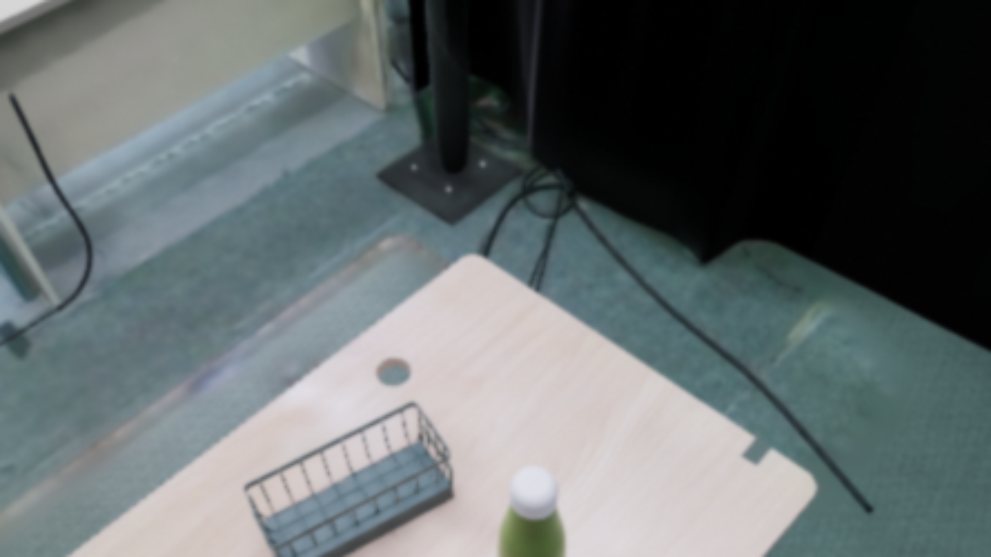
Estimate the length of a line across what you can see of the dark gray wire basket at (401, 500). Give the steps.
Real size ~ 13.2 cm
Edges: (330, 441), (378, 536)
Size in pixels = sqrt((378 - 330)**2 + (536 - 441)**2) = 106 px
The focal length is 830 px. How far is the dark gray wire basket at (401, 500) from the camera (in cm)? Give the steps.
Depth = focal length * real size / size in pixels = 830 * 13.2 / 106 = 103.4 cm
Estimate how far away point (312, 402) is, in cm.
116.3
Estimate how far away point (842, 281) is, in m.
2.102
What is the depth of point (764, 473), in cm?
103.9
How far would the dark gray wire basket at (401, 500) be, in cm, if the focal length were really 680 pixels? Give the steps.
Depth = focal length * real size / size in pixels = 680 * 13.2 / 106 = 84.7 cm
